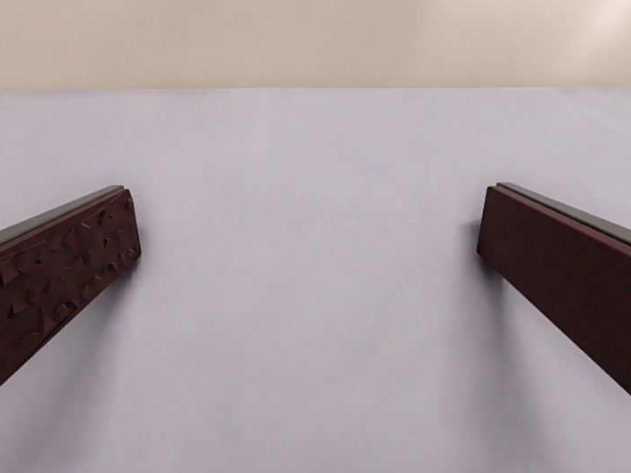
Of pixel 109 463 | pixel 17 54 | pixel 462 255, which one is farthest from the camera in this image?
pixel 17 54

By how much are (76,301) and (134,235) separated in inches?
1.10

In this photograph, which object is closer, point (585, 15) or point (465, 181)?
point (465, 181)

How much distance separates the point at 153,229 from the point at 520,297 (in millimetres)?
104

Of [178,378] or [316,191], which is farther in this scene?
[316,191]

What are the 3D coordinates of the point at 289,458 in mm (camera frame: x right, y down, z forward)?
(-6, 50, 80)

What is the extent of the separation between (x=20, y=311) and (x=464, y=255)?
100mm

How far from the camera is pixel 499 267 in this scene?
0.294 ft

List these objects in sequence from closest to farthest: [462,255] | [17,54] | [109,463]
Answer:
[109,463]
[462,255]
[17,54]

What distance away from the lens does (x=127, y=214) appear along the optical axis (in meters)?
0.093

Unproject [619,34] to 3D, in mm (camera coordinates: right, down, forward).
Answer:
(122, -81, 145)

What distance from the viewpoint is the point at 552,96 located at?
128 mm

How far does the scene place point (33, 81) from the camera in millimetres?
134

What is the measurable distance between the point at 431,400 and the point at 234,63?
13.2 cm

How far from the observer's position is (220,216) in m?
0.106

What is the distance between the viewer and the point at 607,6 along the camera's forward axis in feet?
0.501

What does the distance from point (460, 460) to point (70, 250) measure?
9.4 centimetres

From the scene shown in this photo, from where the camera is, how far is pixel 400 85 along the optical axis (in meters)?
0.133

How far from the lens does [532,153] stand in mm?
117

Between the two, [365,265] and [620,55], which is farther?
[620,55]

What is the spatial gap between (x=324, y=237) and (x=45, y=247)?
6.5 centimetres

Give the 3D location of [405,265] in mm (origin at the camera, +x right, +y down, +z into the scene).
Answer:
(25, 8, 100)

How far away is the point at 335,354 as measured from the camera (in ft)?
0.295
